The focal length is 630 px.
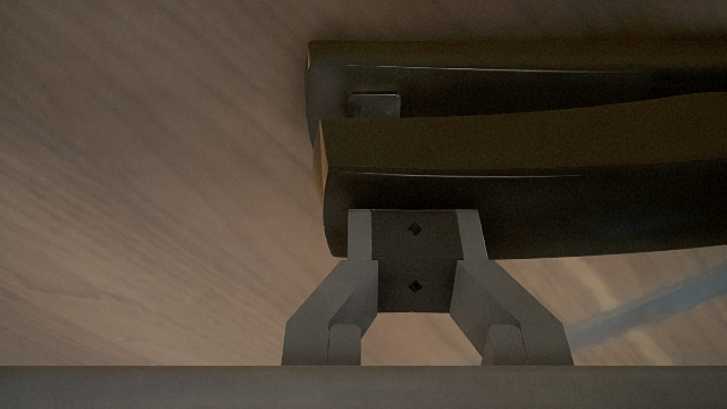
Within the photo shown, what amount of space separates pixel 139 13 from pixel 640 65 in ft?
0.432

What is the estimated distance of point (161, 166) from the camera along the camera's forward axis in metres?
0.202

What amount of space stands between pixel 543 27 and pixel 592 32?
0.014 metres

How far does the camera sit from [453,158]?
140 mm

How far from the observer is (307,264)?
0.234m

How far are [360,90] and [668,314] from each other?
0.553 ft

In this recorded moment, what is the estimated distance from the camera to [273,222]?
0.720 ft

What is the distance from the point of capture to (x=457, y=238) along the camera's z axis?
133mm

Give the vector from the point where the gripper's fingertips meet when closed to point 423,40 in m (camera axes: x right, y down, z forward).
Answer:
(0.005, -0.050, 0.023)

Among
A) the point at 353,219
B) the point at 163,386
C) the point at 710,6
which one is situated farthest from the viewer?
the point at 710,6

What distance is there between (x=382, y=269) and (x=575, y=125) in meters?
0.058

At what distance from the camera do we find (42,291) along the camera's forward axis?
24.5cm

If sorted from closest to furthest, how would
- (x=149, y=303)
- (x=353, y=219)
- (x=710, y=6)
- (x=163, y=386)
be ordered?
1. (x=163, y=386)
2. (x=353, y=219)
3. (x=710, y=6)
4. (x=149, y=303)

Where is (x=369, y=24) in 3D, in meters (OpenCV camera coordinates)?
(0.002, -0.048, 0.169)

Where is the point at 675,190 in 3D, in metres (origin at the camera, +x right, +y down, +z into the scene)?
(0.071, -0.003, 0.143)

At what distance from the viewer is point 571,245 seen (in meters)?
0.154

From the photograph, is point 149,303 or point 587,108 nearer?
point 587,108

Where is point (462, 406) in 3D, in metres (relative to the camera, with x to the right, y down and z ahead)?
(0.015, 0.030, 0.094)

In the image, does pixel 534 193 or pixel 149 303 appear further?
pixel 149 303

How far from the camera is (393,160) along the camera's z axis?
0.139 metres

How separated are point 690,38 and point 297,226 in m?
0.134

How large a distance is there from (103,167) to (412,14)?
0.110 meters

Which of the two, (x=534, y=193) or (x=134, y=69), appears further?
(x=134, y=69)

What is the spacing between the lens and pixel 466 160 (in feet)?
0.458

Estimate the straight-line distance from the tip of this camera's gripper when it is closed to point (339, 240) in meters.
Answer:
0.018

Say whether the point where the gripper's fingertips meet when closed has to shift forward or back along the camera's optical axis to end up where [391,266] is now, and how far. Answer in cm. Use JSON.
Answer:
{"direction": "back", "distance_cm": 1.8}

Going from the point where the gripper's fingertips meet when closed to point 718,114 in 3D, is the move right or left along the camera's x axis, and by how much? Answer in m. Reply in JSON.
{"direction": "right", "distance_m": 0.074}
